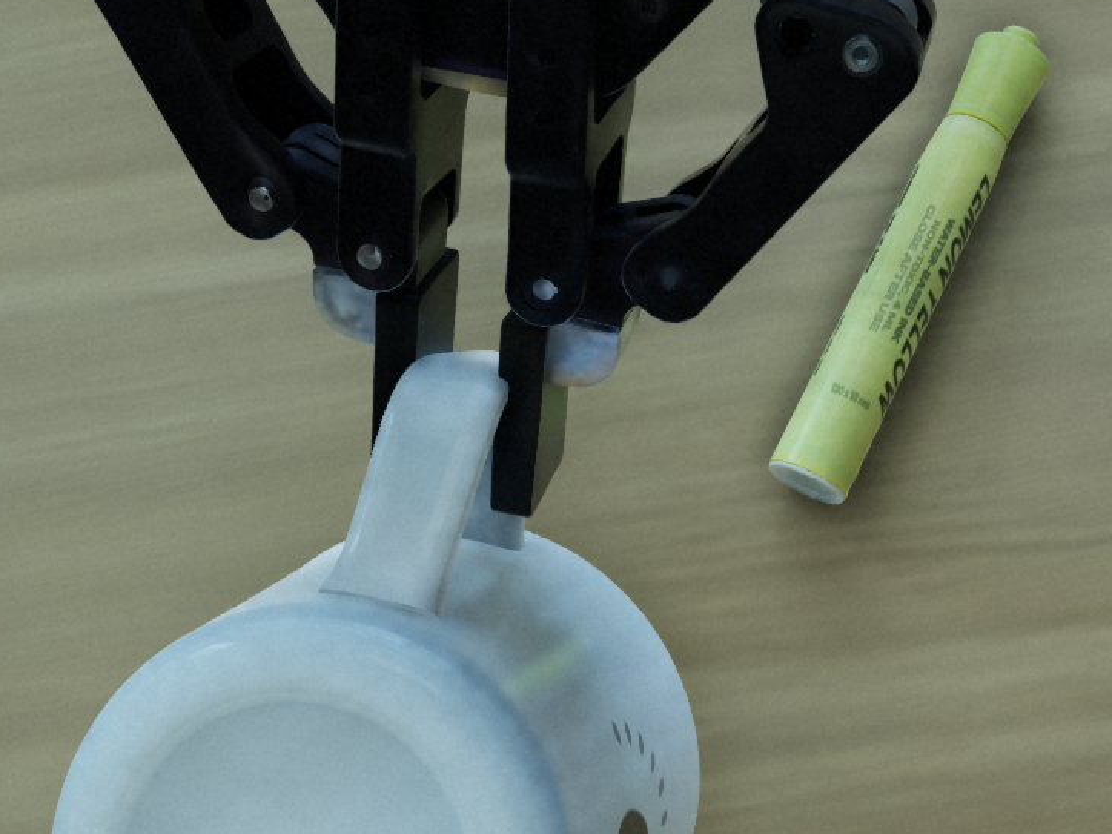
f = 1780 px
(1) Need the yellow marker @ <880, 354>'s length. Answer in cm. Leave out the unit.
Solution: 9.4
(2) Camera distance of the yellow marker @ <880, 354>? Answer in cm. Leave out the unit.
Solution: 38.7
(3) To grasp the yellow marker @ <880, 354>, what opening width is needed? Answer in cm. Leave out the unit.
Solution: 1.8
